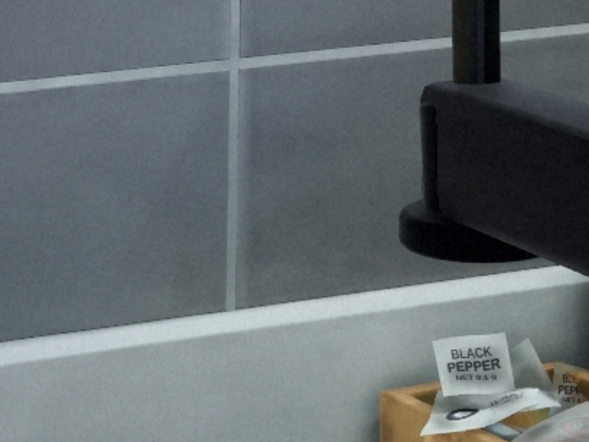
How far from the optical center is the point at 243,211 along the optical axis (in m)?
1.35

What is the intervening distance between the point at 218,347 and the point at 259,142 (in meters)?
0.08

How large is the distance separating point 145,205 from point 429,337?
138 millimetres

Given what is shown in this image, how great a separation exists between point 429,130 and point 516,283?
30.77 inches

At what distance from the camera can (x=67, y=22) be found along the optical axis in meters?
1.29

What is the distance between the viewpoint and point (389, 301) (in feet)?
4.51

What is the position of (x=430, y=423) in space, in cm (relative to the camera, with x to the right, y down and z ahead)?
(5.4, 8.0, 132.3)

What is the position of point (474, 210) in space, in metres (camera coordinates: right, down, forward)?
(0.033, -0.002, 0.607)

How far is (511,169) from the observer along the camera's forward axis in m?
0.59

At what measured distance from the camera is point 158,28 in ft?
4.30

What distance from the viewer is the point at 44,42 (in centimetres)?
129.1

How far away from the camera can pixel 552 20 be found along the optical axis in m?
1.39

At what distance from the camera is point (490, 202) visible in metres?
0.60

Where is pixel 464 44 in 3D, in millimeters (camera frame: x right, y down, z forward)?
(31, -33, 623)

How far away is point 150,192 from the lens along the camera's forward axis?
4.355ft
